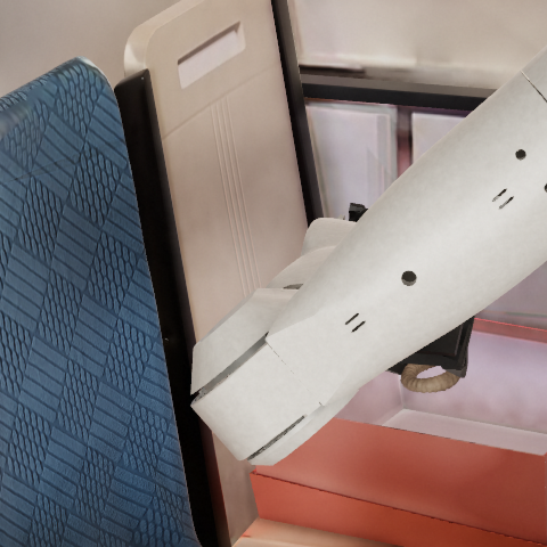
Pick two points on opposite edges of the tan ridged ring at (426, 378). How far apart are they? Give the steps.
True size ≈ 5.3 cm
Edge pixels: (401, 375), (456, 382)
Size in the image = √((456 - 401)² + (382 - 375)²) = 55 px
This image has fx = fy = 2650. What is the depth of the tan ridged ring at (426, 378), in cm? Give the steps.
Depth = focal length × true size / size in the image = 2650 × 5.3 / 55 = 255.4 cm
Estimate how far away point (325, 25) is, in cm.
284.2
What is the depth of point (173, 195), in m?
2.498
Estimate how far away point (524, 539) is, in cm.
247.9
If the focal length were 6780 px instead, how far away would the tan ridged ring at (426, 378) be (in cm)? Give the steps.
Depth = focal length × true size / size in the image = 6780 × 5.3 / 55 = 653.3 cm
